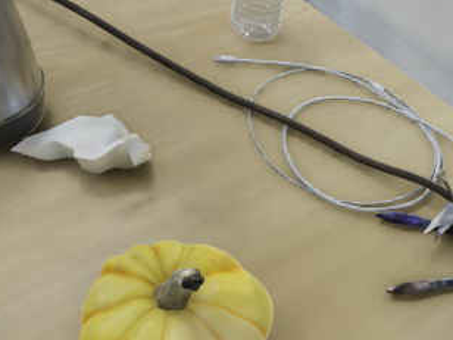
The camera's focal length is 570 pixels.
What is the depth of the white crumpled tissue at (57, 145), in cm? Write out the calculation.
Physical size ≈ 11.7 cm
Edge pixels: (10, 148), (142, 142)
Apparent size = √((142 - 10)² + (148 - 142)²) = 132 px
Depth = focal length · physical size / apparent size = 570 · 11.7 / 132 = 50.5 cm
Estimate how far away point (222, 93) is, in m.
0.62
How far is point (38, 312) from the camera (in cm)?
42.3
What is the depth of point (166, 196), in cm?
52.3
